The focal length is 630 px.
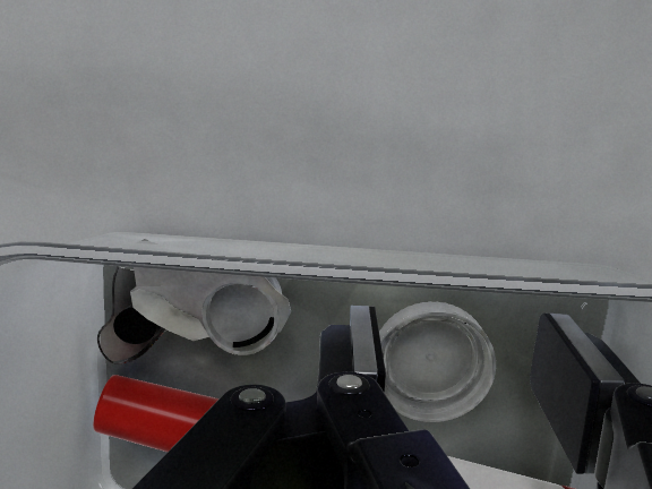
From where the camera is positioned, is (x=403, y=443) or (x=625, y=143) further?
(x=625, y=143)

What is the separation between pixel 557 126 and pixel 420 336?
0.064 m

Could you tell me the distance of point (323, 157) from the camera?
160 millimetres

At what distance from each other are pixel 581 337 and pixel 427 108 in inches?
2.57

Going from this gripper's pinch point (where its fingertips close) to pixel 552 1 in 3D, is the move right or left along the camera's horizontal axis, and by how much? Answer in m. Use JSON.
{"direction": "right", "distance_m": 0.020}

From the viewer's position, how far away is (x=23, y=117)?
0.158 meters

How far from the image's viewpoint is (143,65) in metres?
0.154

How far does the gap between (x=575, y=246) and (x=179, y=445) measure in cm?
11.5

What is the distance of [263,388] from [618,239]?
0.343 feet

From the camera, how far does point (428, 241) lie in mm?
167

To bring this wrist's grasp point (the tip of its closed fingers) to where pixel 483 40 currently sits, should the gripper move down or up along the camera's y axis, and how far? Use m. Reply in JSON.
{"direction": "up", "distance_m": 0.074}

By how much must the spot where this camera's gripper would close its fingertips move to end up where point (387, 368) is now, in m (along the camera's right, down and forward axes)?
(-0.017, 0.008, 0.003)

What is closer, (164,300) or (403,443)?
(403,443)

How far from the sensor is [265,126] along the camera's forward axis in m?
0.158

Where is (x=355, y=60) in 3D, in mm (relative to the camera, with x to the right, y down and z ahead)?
(7, -44, 153)

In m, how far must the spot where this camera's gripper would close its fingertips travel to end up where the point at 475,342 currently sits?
0.008

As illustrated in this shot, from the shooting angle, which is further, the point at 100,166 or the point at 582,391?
the point at 100,166

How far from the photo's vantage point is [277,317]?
15.7cm

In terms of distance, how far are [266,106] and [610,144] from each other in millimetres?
86

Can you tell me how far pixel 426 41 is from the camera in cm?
15.2

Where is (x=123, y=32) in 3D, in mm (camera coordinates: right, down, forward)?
(-49, -51, 152)

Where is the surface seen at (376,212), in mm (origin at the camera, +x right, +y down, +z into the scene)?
(13, -8, 164)

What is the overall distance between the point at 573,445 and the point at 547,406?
0.018 meters

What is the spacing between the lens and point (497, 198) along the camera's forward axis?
0.163m

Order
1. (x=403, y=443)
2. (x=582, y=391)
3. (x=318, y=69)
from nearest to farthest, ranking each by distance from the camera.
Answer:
(x=403, y=443) < (x=582, y=391) < (x=318, y=69)

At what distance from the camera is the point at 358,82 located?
0.155 meters

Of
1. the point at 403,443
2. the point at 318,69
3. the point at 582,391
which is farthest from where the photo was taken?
the point at 318,69
